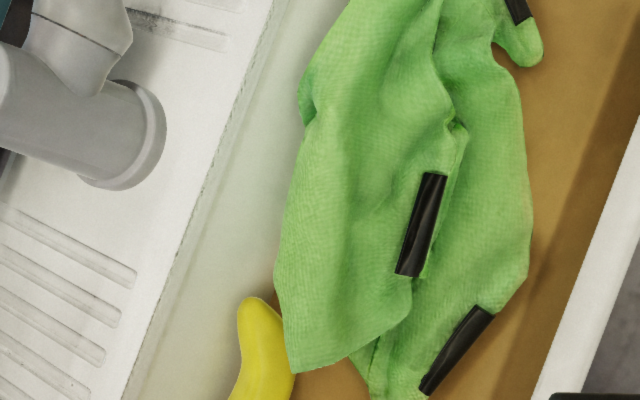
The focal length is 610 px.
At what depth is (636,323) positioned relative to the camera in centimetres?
68.7

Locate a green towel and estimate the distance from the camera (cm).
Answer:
(407, 160), 29.1 cm

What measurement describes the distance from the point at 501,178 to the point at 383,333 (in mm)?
92

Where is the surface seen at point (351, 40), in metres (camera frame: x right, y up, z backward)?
(0.015, 0.075, -0.288)

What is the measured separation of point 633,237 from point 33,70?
0.211 meters

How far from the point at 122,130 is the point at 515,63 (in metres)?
0.186

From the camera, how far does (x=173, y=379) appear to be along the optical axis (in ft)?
0.959

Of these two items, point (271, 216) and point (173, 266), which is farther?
point (271, 216)

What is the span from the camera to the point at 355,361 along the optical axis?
12.03 inches

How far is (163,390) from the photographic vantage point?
288 mm

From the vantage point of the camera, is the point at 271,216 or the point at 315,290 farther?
the point at 271,216

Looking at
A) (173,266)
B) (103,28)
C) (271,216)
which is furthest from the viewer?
(271,216)

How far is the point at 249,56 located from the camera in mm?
259

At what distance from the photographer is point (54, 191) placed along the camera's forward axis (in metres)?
0.292

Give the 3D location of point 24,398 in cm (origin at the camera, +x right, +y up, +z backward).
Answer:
(-13.5, -9.1, -28.2)

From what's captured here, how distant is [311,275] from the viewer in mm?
275

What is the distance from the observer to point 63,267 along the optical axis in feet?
0.926

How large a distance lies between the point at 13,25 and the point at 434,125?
204mm
